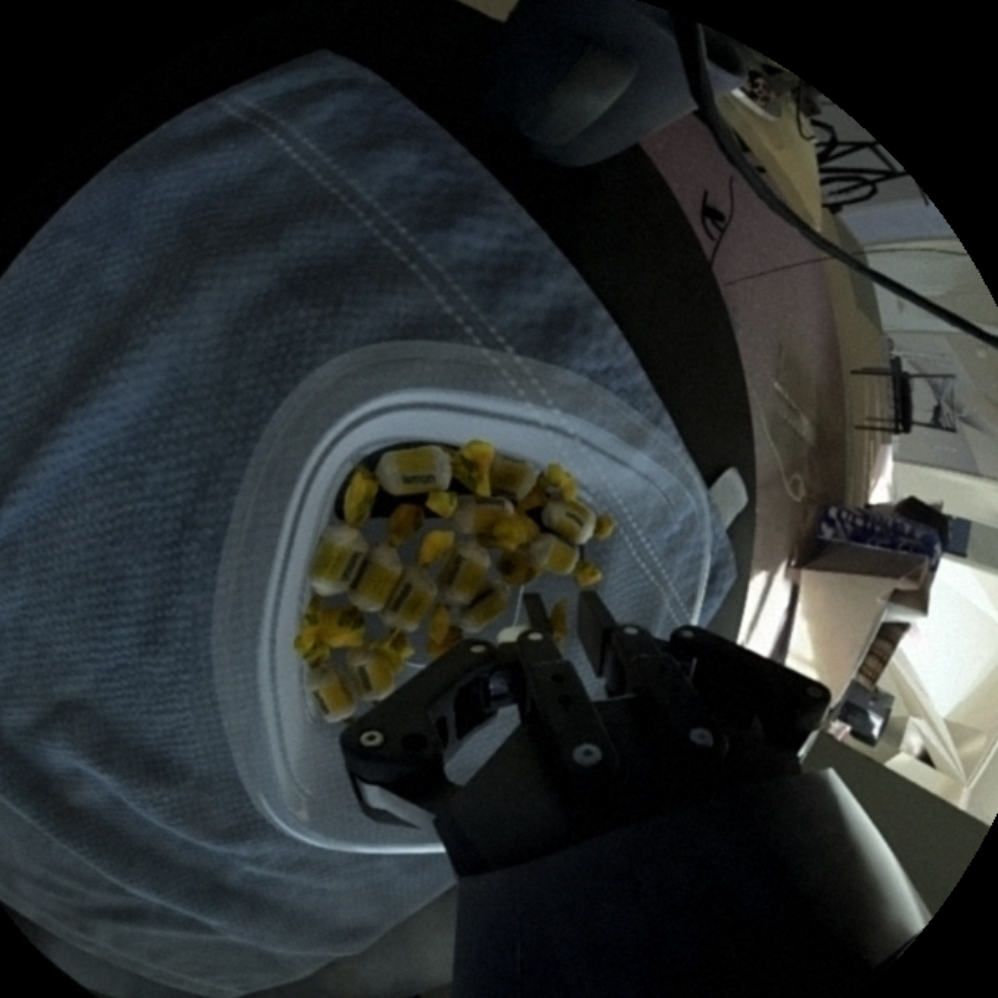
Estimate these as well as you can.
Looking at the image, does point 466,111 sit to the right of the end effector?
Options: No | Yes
No
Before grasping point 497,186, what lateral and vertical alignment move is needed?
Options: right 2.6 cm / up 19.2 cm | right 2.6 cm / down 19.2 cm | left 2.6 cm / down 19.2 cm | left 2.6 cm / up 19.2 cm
left 2.6 cm / up 19.2 cm
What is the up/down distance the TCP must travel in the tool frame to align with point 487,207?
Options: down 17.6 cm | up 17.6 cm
up 17.6 cm
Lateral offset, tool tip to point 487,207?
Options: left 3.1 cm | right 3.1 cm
left 3.1 cm
